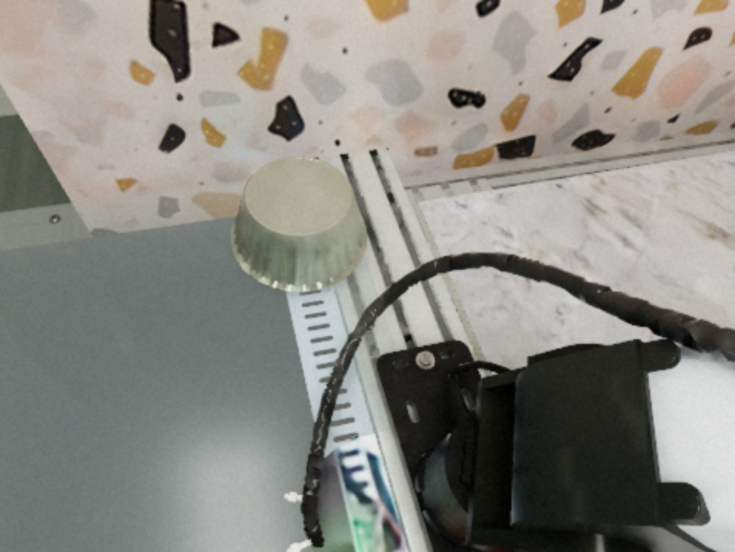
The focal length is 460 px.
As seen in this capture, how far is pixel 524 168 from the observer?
1.755 ft

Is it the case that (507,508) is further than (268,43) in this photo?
No

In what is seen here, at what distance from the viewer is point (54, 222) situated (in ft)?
1.24

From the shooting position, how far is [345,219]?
1.157 feet

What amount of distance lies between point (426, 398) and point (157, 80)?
1.026 ft

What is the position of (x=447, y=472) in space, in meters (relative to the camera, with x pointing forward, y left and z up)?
(0.234, -0.040, -0.100)

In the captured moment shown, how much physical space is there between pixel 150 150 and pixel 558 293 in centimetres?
36.9

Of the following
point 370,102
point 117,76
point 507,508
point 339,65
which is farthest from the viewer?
point 370,102

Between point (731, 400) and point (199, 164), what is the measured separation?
41.0cm

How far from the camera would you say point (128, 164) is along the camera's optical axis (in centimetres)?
40.4

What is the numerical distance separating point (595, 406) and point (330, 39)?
0.33 metres

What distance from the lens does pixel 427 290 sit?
394 millimetres

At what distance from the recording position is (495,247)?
1.373 feet

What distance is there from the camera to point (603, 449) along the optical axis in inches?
6.67

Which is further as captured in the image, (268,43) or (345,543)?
(268,43)

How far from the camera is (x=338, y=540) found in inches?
10.80

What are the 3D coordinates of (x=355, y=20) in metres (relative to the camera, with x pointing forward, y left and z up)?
(0.370, 0.012, 0.193)
